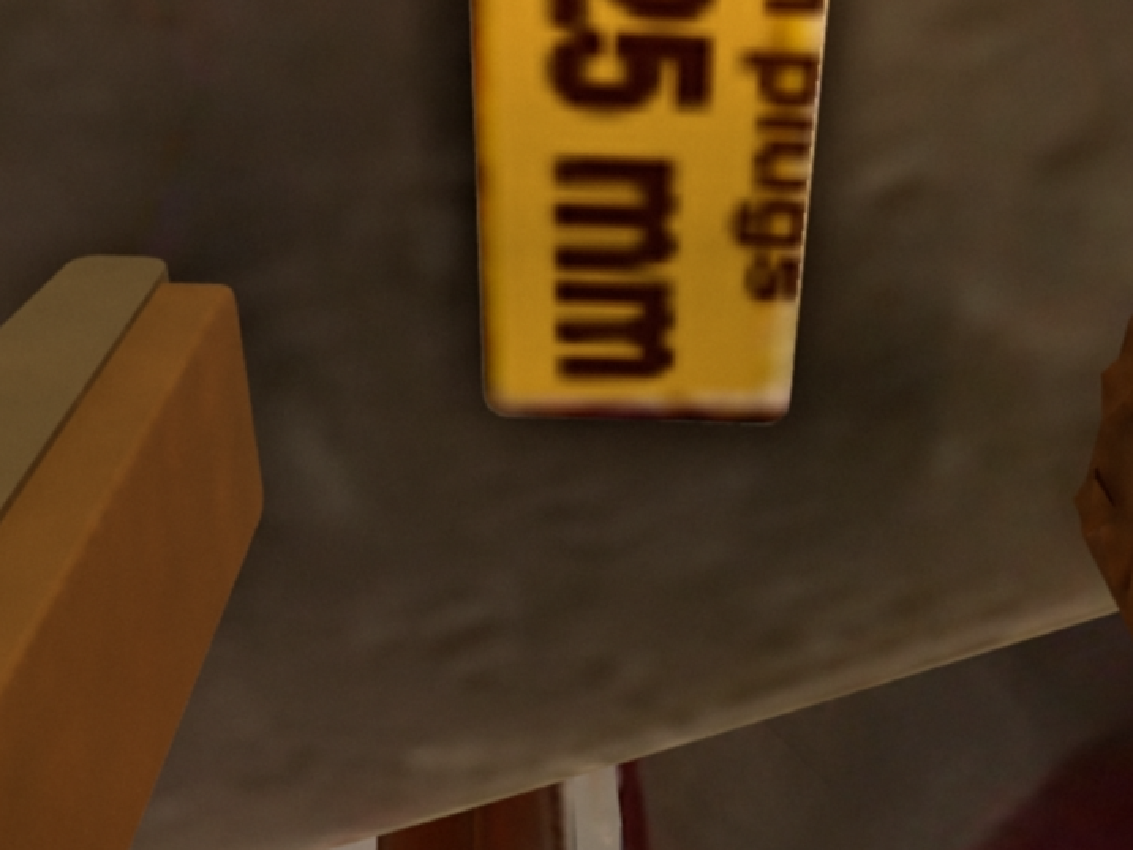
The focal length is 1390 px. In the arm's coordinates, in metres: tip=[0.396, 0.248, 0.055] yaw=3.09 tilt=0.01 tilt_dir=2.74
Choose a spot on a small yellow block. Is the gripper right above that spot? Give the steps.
Small yellow block: pixel (669, 48)
Where the gripper would land: (666, 323)
Offset right in the image: about -0.001 m
Offset up in the image: about 0.014 m
Image right, in the arm's axes = (cos(yaw), sin(yaw)) = (cos(3.09), sin(3.09)) = (-0.999, 0.052)
Image up, in the arm's axes = (-sin(yaw), cos(yaw)) = (-0.052, -0.999)
Move = offset right * image right + offset up * image up = -0.001 * (-0.999, 0.052) + 0.014 * (-0.052, -0.999) = (0.000, -0.014) m
Goal = tip + move = (0.396, 0.248) + (0.000, -0.014) = (0.396, 0.234) m
Length of the move = sqrt(0.000^2 + (-0.014)^2) = 0.014 m
Lined up (within 0.02 m)? 0.014 < 0.02, so yes
